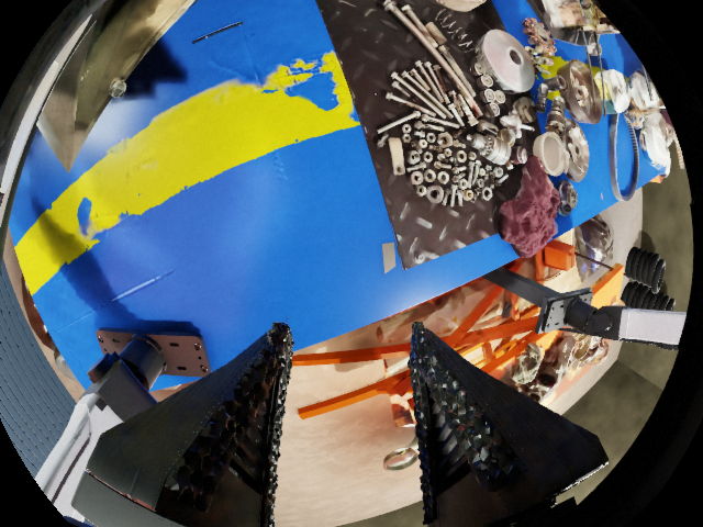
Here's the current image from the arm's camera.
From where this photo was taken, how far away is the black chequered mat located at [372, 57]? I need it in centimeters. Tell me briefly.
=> 26.2 centimeters or so.
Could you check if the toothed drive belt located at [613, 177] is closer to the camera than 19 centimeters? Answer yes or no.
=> no
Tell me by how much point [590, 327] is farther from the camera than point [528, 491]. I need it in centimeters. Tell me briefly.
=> 33.3 centimeters farther.
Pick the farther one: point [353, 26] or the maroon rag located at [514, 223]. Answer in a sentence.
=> My answer is the maroon rag located at [514, 223].
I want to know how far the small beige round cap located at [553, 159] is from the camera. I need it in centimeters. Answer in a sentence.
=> It's about 33.5 centimeters away.
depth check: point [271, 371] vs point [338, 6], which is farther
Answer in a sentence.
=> Point [338, 6] is further away.
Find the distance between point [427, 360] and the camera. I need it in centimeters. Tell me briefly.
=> Estimated at 7.5 centimeters.
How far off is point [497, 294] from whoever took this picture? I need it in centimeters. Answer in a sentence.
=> Point [497, 294] sits about 130.5 centimeters away.
